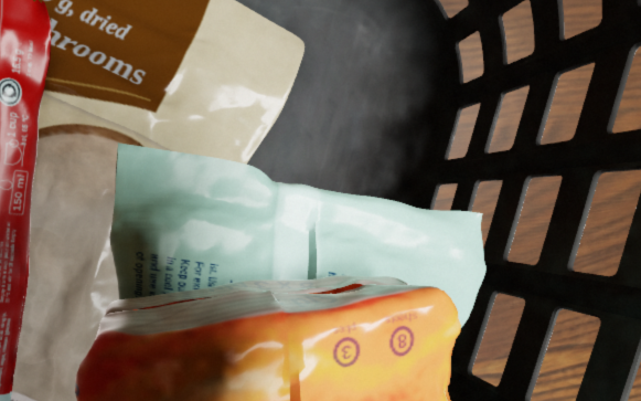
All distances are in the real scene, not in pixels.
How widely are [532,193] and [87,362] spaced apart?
0.250 m

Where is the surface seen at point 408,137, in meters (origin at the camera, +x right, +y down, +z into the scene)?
(0.036, -0.026, 0.212)

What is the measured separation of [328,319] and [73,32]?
0.437ft

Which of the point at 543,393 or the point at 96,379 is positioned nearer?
the point at 96,379

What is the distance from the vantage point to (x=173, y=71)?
0.502ft

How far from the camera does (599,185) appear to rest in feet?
0.895

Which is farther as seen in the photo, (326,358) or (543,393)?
(543,393)

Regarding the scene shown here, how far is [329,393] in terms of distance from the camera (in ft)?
0.203

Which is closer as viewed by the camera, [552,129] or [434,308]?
[434,308]

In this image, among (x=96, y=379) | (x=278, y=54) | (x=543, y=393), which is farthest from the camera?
(x=543, y=393)

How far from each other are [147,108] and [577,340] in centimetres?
25.2

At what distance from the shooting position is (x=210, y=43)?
6.34 inches

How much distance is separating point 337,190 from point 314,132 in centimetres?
2.6

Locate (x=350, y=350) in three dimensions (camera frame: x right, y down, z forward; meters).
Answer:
(0.004, 0.021, 0.063)

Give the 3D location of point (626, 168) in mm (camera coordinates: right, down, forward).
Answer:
(72, -7, 124)

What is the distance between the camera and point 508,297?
0.841 feet

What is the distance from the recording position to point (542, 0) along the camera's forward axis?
16.1cm

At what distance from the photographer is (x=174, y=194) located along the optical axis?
8.7 cm

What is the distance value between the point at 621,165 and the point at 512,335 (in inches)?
6.18

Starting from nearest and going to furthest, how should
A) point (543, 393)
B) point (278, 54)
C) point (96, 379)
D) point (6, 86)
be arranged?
point (96, 379), point (6, 86), point (278, 54), point (543, 393)

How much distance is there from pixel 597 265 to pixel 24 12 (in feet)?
0.941

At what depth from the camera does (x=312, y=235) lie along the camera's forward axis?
0.308 feet

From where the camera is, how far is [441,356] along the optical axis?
69 millimetres
